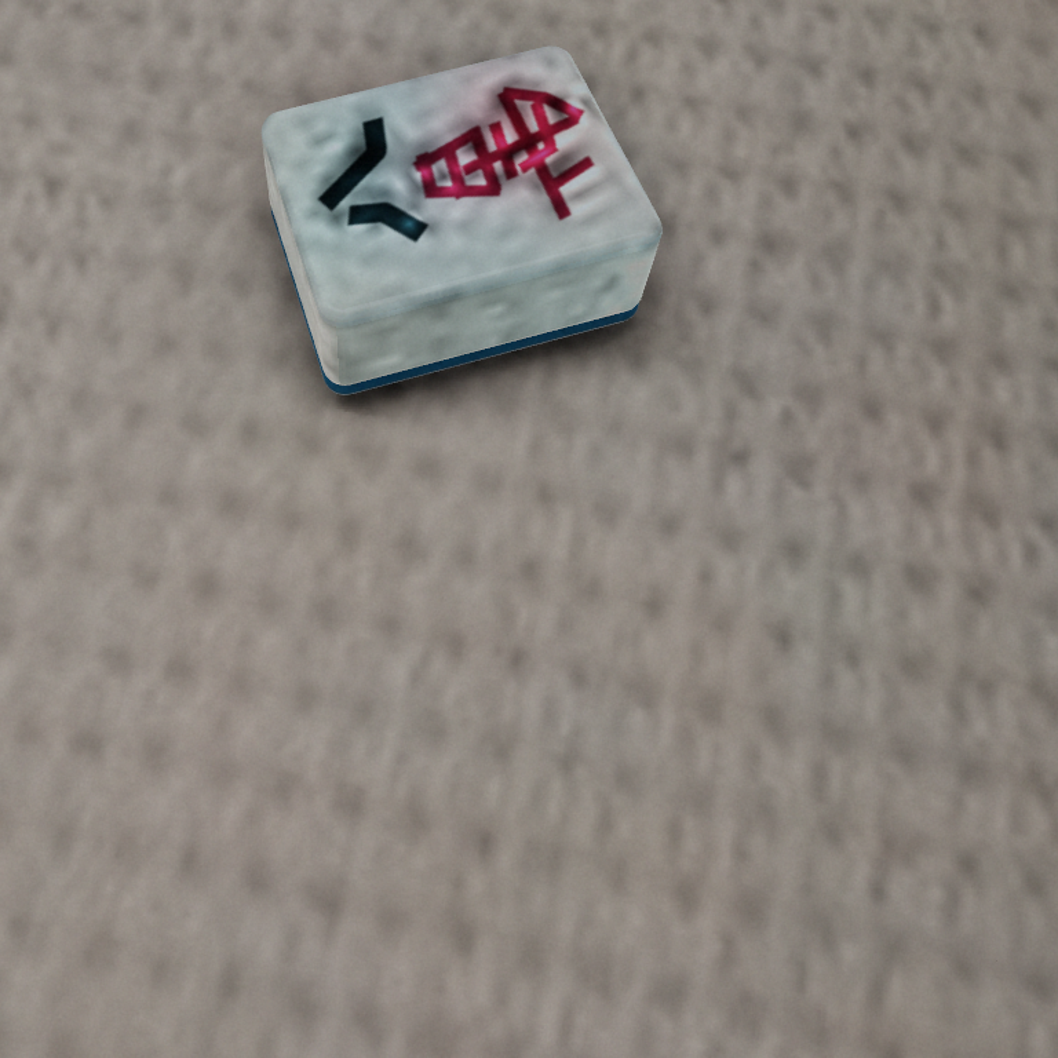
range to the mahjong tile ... 6.4 inches
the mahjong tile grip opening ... 1.8 inches
